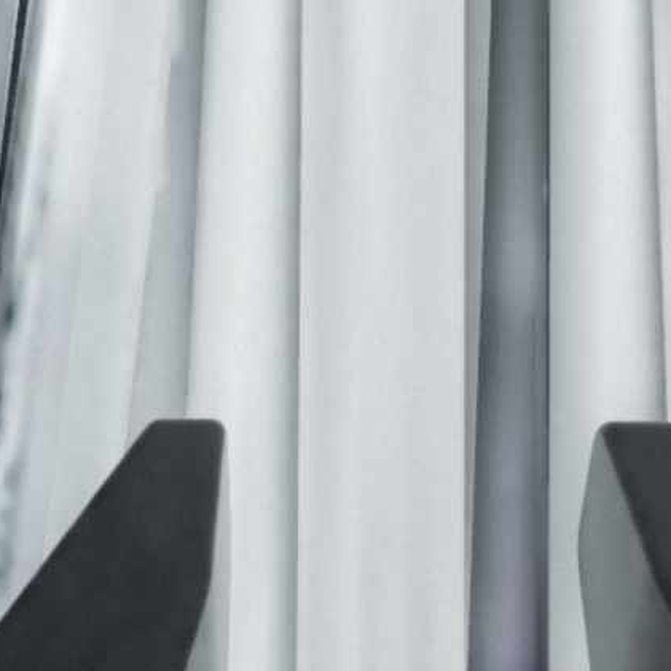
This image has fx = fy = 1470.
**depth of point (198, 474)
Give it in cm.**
approximately 7 cm

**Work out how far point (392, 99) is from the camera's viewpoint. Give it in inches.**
approximately 4 in

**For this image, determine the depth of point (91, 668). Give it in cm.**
approximately 6 cm

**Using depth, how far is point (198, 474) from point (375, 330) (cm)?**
approximately 4 cm

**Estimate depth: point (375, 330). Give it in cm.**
approximately 11 cm

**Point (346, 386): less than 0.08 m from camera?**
no

